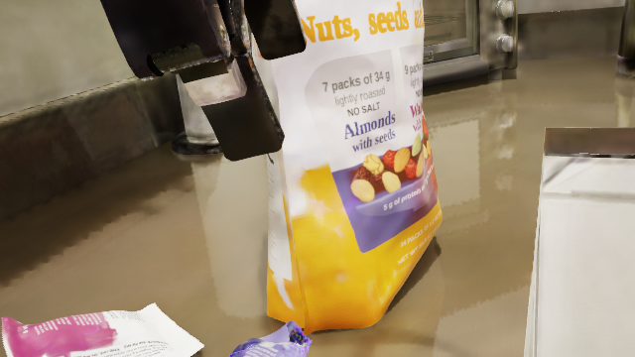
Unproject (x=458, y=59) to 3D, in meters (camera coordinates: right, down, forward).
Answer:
(0.275, -0.232, 1.134)

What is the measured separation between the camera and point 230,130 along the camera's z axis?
200mm

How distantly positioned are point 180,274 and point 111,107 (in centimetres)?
46.5

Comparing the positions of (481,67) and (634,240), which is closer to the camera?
(634,240)

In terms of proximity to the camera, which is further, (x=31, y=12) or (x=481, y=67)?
(x=481, y=67)

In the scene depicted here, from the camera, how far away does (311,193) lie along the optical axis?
1.255 feet

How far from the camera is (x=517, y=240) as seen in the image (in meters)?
0.519

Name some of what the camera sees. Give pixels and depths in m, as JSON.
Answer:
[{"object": "paper towel holder", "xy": [209, 145], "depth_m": 0.897}]

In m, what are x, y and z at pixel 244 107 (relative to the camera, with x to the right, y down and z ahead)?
(-0.024, -0.024, 0.195)

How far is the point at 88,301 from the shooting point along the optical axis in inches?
19.43

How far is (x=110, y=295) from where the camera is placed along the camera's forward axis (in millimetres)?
501

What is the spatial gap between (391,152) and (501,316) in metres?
0.139

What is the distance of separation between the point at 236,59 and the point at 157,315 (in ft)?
1.016

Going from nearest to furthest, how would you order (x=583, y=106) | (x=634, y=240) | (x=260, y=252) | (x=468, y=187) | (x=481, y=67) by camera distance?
(x=260, y=252) < (x=468, y=187) < (x=634, y=240) < (x=583, y=106) < (x=481, y=67)

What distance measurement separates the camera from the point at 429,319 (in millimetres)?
416

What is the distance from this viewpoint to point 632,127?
80.5 cm

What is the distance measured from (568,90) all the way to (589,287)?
1.180ft

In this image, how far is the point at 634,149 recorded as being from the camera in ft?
2.669
